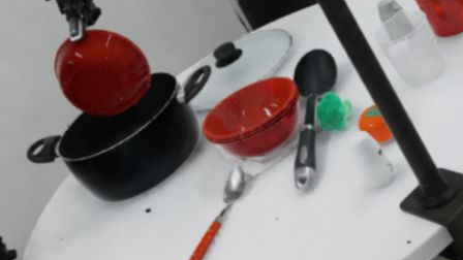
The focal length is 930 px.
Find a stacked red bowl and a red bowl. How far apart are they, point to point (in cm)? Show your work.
Stacked red bowl: at (245, 145), depth ≈ 139.3 cm
Red bowl: at (114, 73), depth ≈ 147.5 cm
Gap across the image ≈ 22.6 cm
Depth gap = 147.5 - 139.3 = 8.2 cm
Total distance = √(gap across the image² + depth gap²) = √(22.6² + 8.2²) = 24.0 cm
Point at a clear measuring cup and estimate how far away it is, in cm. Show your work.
Position in the image: (399, 35)
Edge pixels: (393, 16), (433, 77)
Apparent size = √((433 - 393)² + (77 - 16)²) = 73 px
Physical size ≈ 11.2 cm
Distance = focal length × physical size / apparent size = 930 × 11.2 / 73 = 142.7 cm
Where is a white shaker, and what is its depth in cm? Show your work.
Position in the image: (377, 179)
Edge pixels: (358, 132), (385, 186)
Apparent size = √((385 - 358)² + (186 - 132)²) = 60 px
Physical size ≈ 7.8 cm
Distance = focal length × physical size / apparent size = 930 × 7.8 / 60 = 120.9 cm
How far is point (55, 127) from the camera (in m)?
2.791
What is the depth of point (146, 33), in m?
2.726
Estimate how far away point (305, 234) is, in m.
1.202
